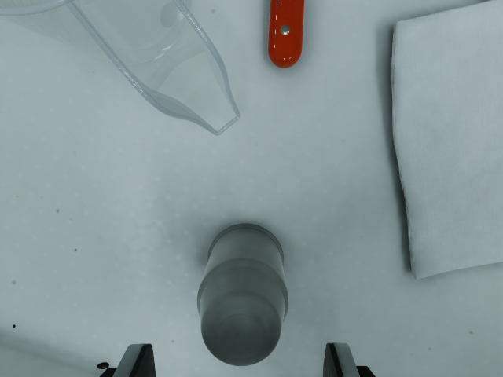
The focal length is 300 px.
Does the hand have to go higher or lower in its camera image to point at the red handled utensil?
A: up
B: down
A
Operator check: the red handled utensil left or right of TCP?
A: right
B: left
A
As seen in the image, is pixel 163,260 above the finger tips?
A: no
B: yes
B
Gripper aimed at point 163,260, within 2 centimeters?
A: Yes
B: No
B
